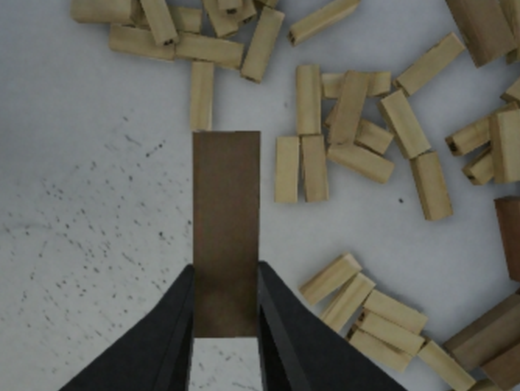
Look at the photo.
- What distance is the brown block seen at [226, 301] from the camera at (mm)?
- It's roughly 109 millimeters from the lens.
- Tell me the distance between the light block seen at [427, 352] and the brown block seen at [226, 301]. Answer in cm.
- 24 centimeters
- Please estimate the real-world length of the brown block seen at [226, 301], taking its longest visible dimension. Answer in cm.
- About 7 centimeters.
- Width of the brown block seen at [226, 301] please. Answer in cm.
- I'd estimate 2 centimeters.
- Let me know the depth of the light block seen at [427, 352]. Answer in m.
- That's 0.26 meters.
